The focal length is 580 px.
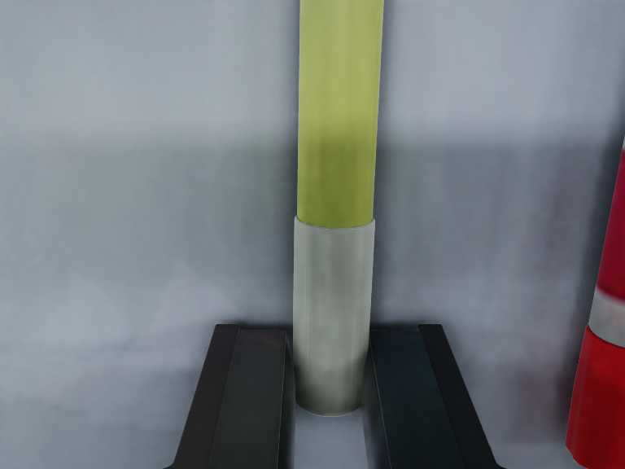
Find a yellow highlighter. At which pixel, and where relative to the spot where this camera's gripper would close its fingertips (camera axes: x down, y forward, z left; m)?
(347, 155), offset (-0.042, -0.024, -0.003)

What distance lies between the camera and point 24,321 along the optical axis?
126mm

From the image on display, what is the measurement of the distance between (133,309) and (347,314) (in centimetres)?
4.8

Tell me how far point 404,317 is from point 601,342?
0.039 meters

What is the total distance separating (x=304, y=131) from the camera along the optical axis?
102 millimetres

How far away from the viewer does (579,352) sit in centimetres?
12.9

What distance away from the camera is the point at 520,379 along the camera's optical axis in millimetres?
131

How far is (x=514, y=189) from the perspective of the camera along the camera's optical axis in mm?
117

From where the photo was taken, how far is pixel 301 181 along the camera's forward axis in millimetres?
105

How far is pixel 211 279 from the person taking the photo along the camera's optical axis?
4.84 inches

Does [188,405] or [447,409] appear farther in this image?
[188,405]

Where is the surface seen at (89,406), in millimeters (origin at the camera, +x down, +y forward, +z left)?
(39, 133, 51)

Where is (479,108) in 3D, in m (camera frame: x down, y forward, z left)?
(-0.024, 0.112, -0.032)

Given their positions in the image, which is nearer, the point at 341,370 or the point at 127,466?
the point at 341,370

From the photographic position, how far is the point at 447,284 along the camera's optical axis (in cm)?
12.4

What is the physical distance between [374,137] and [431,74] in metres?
0.019

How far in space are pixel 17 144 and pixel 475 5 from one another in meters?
0.091

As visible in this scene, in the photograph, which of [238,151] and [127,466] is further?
[127,466]
